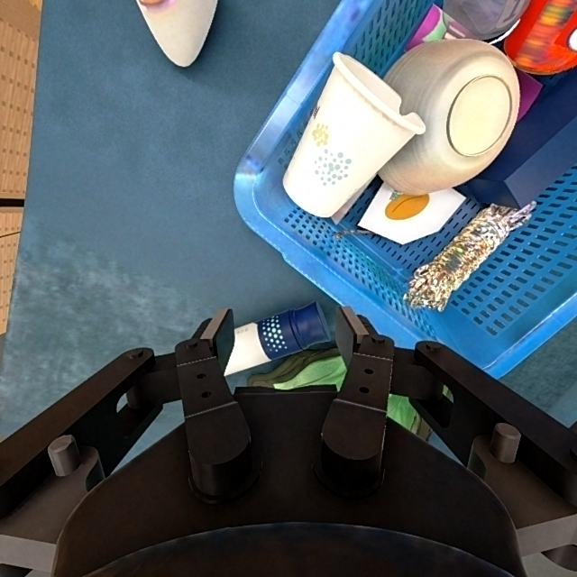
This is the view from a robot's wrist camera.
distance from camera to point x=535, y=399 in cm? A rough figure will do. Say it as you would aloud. Thirty-five centimetres.
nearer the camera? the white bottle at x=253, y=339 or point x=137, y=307 The white bottle at x=253, y=339.
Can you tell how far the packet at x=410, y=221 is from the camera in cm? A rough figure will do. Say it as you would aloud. Twenty-nine centimetres.
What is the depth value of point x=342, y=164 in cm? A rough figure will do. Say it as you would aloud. Nineteen centimetres.
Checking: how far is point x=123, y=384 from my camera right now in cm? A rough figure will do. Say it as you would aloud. Nine centimetres.
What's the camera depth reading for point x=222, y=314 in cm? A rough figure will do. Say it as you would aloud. Fourteen centimetres.
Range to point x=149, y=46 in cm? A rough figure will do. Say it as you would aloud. Twenty-eight centimetres.
